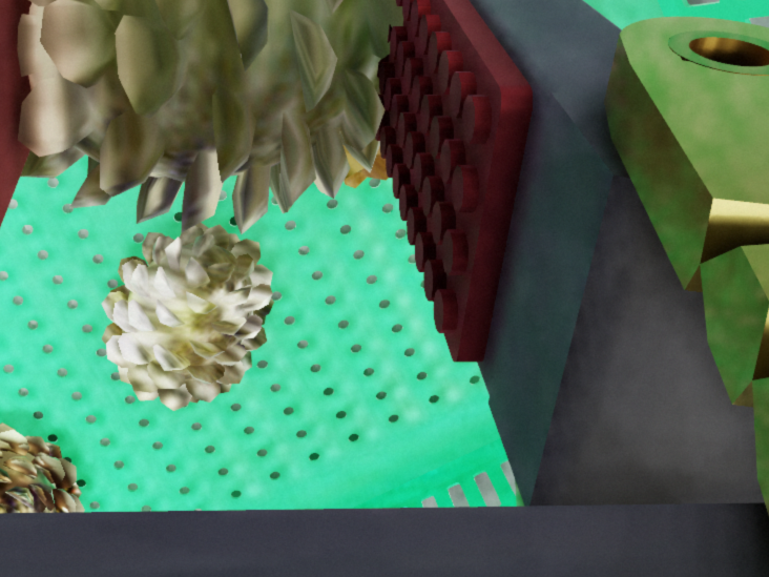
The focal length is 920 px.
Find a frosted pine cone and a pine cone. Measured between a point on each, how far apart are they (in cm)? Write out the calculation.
Frosted pine cone: pixel (175, 334), depth ~ 20.6 cm
Pine cone: pixel (151, 6), depth ~ 8.4 cm
Difference across the image ~ 4.7 cm
Depth difference = 20.6 - 8.4 = 12.2 cm
Total distance = sqrt(difference across the image**2 + depth difference**2) = sqrt(4.7**2 + 12.2**2) = 13.1 cm
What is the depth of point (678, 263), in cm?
3.6
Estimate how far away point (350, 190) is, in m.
0.227
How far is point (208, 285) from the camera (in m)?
0.204
